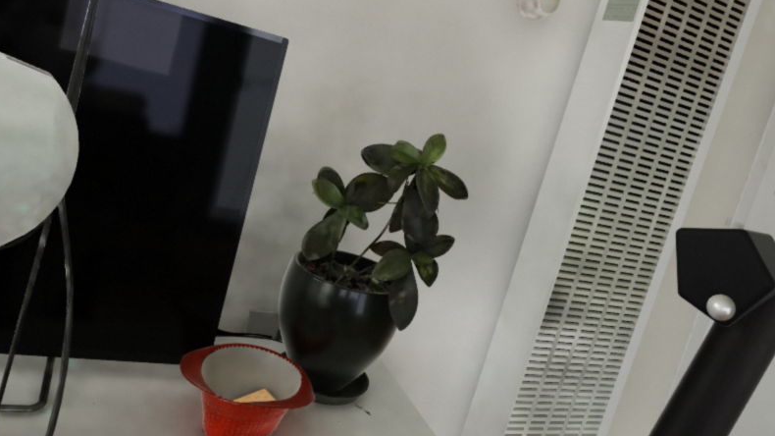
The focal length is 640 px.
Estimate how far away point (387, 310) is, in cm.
112.5
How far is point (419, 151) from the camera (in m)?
1.14
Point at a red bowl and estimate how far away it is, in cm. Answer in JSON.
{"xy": [235, 374], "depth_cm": 108.1}
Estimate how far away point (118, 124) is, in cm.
96.9
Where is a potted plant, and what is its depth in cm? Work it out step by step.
Location: (321, 327)
Edge pixels: (328, 391), (404, 141)
Size in pixels = sqrt((404 - 328)**2 + (391 - 141)**2) = 261 px
True size ~ 48.1 cm
Depth = focal length * true size / size in pixels = 640 * 48.1 / 261 = 117.9 cm
